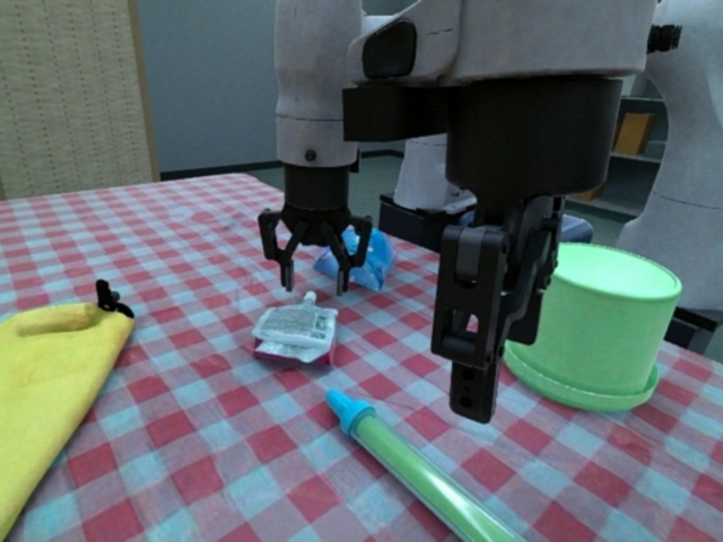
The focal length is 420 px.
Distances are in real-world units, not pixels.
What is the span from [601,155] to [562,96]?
0.034m

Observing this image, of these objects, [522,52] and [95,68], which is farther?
[95,68]

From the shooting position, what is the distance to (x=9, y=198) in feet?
3.367

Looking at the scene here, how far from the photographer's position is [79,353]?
0.398m

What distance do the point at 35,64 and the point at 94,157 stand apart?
0.263 m

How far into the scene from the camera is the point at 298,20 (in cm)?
37.9

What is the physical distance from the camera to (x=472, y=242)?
6.76 inches

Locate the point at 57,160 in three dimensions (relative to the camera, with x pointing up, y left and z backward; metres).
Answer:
(0.298, 0.824, -1.113)

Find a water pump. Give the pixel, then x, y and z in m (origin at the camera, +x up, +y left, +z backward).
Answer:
(442,484), at (-0.146, -0.055, -0.291)

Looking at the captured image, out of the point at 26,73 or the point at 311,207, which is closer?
the point at 311,207

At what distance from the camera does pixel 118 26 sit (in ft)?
3.895

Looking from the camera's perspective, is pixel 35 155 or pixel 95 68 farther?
pixel 95 68

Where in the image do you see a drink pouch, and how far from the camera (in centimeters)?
[279, 332], 43.6 centimeters

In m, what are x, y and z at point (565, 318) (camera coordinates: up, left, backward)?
(-0.043, -0.185, -0.393)

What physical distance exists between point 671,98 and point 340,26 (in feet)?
1.464

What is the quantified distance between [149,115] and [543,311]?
1384mm

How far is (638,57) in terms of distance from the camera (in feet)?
0.556

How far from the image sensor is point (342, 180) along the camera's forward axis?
1.517 feet

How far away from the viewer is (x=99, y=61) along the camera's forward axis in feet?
3.810
